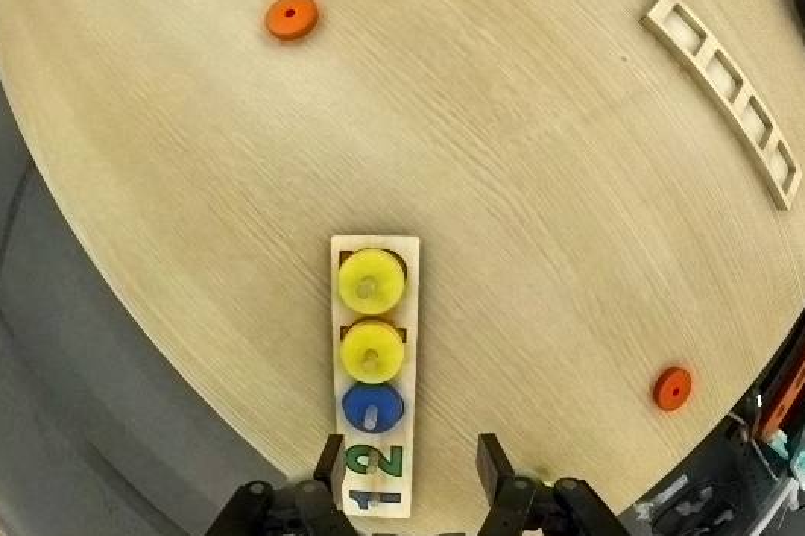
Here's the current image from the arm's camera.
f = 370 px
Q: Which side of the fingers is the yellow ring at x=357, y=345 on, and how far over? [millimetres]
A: About 30 millimetres to the left.
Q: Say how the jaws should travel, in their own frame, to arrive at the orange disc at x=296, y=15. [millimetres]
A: It's 75 millimetres to the left, 256 millimetres up and 62 millimetres forward in the gripper's frame.
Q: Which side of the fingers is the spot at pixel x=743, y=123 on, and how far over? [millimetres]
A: About 275 millimetres to the right.
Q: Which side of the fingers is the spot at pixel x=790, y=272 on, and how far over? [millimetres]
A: About 383 millimetres to the right.
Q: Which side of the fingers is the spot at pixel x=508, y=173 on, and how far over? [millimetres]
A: About 63 millimetres to the right.
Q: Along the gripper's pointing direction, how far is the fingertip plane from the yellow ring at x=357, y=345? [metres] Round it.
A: Approximately 0.04 metres.
